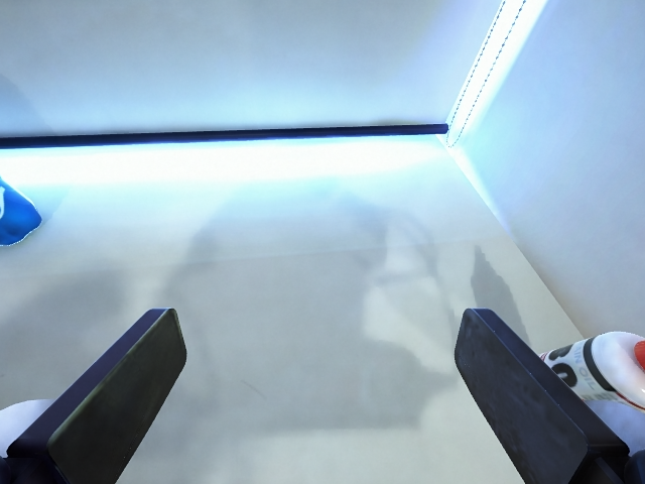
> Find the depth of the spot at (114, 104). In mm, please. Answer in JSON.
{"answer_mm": 324}
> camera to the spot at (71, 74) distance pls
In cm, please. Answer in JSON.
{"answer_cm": 29}
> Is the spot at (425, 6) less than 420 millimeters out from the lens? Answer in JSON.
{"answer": true}
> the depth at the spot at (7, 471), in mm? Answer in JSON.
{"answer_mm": 36}
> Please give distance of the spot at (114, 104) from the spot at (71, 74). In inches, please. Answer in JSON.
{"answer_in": 2}
